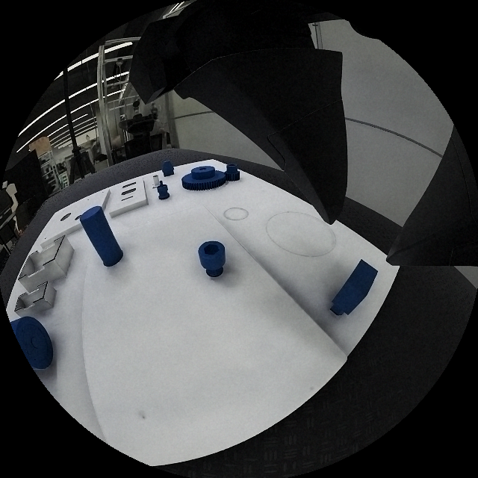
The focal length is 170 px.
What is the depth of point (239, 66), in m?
0.019
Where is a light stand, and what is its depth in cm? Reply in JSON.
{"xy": [75, 151], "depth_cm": 42.5}
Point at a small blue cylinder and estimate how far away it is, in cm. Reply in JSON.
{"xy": [213, 259], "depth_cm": 7.3}
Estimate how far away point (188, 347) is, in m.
0.054
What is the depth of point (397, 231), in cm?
15.0
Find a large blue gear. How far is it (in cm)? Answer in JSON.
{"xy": [210, 173], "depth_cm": 20.7}
